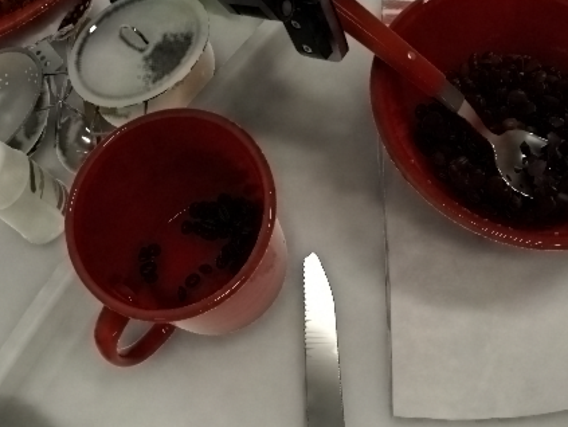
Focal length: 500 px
The image puts the spot at column 379, row 420 at a depth of 225 mm.
Measured from the camera, the closer of the spoon at column 349, row 14 and the spot at column 438, row 227 is the spoon at column 349, row 14.
From the lens, the spot at column 411, row 293 is about 242 mm away.
